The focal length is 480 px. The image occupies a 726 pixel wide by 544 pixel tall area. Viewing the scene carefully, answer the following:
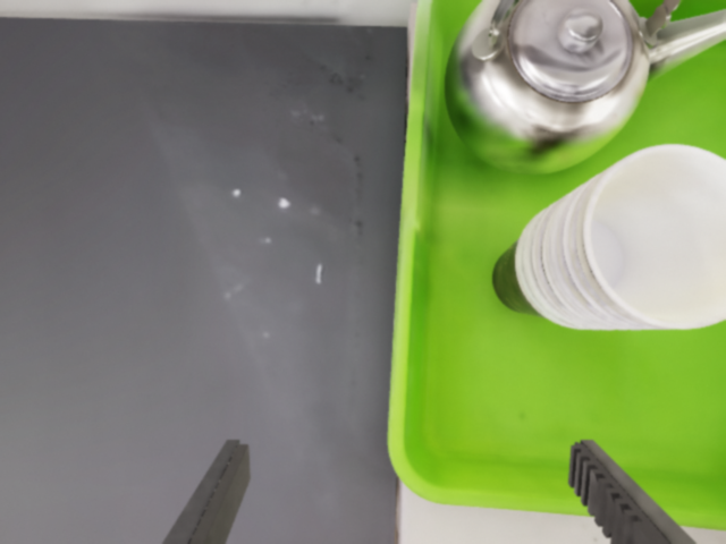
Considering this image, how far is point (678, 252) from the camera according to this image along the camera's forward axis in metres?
0.23

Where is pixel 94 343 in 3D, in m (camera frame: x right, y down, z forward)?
(-0.199, 0.053, 0.357)

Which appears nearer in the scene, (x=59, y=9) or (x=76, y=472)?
(x=76, y=472)

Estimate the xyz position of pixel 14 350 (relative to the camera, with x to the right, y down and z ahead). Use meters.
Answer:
(-0.258, 0.058, 0.357)

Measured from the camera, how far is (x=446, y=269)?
1.168ft

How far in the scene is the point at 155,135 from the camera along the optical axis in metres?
0.38

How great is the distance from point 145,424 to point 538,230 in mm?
298

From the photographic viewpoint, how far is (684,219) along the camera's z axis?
22.1cm

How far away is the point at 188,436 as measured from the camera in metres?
0.35

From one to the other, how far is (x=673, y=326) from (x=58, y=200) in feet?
1.33

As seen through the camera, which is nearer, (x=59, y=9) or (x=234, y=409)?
(x=234, y=409)

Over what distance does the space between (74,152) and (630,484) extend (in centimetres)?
41.4

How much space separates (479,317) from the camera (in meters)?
0.35

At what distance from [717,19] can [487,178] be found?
16.2cm

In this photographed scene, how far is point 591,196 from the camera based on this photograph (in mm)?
187

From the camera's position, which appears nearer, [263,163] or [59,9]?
[263,163]

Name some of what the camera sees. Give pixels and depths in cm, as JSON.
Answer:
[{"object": "steel kettle lid", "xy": [588, 48], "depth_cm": 27.3}]

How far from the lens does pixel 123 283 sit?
362mm
